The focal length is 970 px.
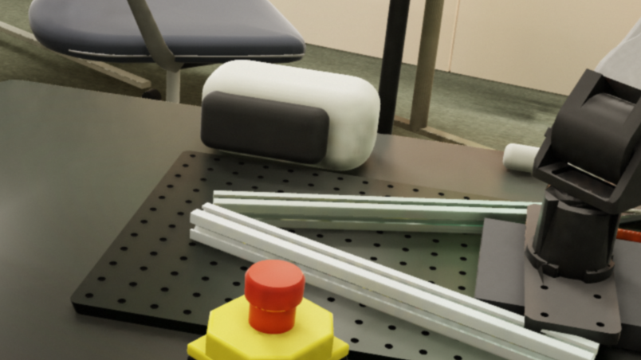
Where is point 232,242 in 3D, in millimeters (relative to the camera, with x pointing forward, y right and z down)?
(807, -73, 52)

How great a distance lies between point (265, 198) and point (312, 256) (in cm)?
11.1

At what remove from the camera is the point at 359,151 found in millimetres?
977

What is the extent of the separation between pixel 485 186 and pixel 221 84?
29.0cm

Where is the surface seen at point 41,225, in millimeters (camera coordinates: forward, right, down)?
(842, -241, 39)

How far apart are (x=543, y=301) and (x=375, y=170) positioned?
327 mm

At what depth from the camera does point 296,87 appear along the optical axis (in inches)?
38.24

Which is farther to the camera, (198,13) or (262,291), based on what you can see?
(198,13)

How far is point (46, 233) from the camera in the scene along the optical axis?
0.829 metres

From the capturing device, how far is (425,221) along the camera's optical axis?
0.873m

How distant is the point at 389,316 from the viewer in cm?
74.2

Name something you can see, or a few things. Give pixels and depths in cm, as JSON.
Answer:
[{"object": "stop button", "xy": [269, 334], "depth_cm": 61.0}, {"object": "headset", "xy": [330, 133], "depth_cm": 96.3}]

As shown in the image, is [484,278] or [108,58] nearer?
[484,278]

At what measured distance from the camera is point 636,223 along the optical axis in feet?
2.951

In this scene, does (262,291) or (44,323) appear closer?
(262,291)

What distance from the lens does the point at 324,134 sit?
954mm

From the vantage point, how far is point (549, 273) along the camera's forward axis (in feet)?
2.484

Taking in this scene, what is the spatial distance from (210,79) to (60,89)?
0.243 m
